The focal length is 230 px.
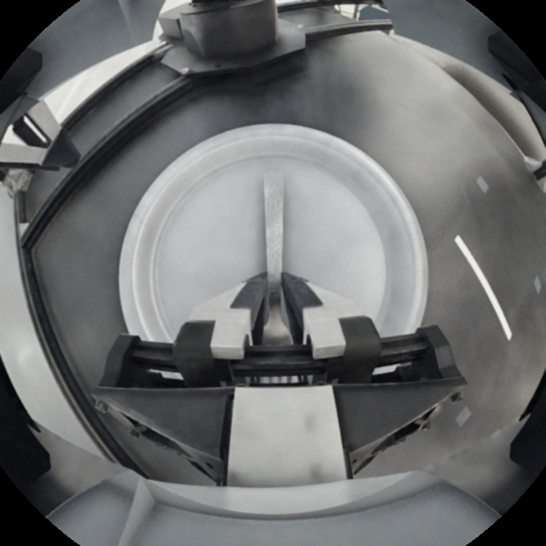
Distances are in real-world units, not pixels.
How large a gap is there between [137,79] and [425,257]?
1.536ft

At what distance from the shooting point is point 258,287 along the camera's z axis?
12.2 cm

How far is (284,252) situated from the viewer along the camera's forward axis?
183mm

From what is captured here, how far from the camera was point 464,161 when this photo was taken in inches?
7.61

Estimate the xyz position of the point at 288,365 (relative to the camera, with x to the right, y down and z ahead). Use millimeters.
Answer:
(6, 34, 81)

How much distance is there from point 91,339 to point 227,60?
1.156 feet

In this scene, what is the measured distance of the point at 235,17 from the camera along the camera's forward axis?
138 mm

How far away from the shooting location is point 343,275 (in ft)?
0.585

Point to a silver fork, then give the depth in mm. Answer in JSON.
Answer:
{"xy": [273, 179], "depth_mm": 177}

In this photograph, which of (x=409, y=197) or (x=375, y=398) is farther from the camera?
(x=409, y=197)

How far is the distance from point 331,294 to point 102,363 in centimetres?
22.5

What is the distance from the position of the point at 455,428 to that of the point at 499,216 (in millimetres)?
256

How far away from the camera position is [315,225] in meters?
0.185

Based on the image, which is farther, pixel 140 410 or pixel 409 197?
pixel 409 197

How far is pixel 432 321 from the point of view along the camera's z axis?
17.0 centimetres

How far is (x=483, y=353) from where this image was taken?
161 millimetres

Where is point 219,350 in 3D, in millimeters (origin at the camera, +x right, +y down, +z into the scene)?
(-18, 27, 75)

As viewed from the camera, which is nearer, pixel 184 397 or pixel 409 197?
pixel 184 397
